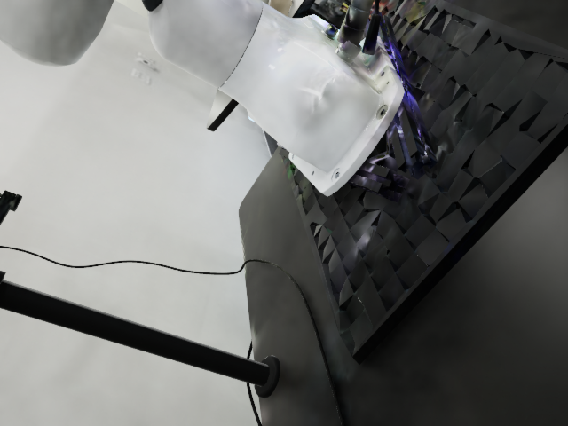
What's the distance from my viewpoint to the point at [100, 20] in mm? Format: JSON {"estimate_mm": 528}
Going by depth from the camera, is the point at [165, 294] the nearer one relative to the point at [382, 213]? Format: JSON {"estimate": false}
Is the point at [441, 27] less than 800 mm away from where the picture was taken? Format: JSON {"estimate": true}
Is the point at [260, 425] in excess of 700 mm from the lens? Format: JSON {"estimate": false}
Which of these two is further from the camera: the point at [42, 222], the point at [360, 412]? Format: JSON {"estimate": "point at [42, 222]"}
how far away is the point at [165, 294] from the point at [100, 20]
Measure in mm. Format: JSON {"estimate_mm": 1180}
Measure the point at [382, 213] to the point at [441, 27], straight line. Measure in mm. Format: JSON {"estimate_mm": 227}
